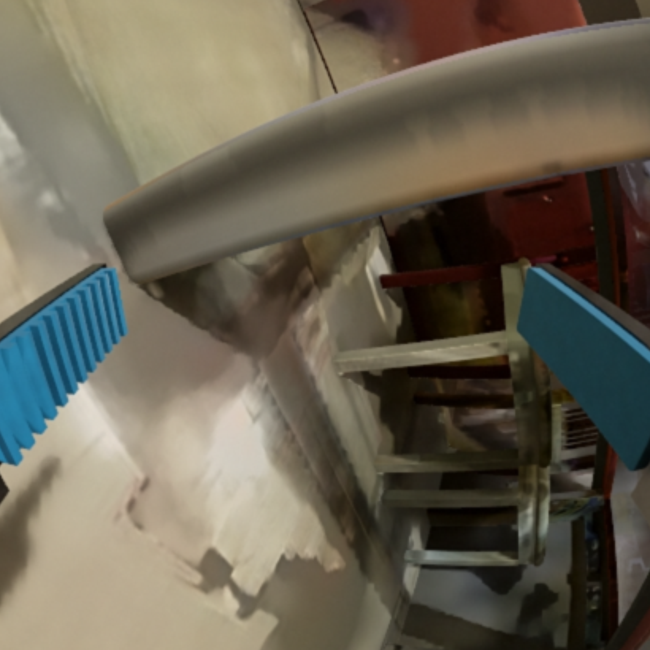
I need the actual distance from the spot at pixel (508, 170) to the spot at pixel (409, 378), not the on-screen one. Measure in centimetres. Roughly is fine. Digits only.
134
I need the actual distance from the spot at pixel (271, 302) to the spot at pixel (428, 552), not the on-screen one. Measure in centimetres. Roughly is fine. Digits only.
111
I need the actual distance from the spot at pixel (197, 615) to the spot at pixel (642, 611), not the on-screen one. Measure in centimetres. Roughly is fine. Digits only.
93
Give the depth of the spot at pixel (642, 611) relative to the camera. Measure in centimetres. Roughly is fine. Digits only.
57
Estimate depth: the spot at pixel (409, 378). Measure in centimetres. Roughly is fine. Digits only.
158
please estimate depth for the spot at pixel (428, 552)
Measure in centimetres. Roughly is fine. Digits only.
131
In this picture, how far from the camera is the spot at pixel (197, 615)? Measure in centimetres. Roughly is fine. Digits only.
51
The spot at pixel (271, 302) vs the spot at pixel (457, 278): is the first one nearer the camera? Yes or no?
Yes.
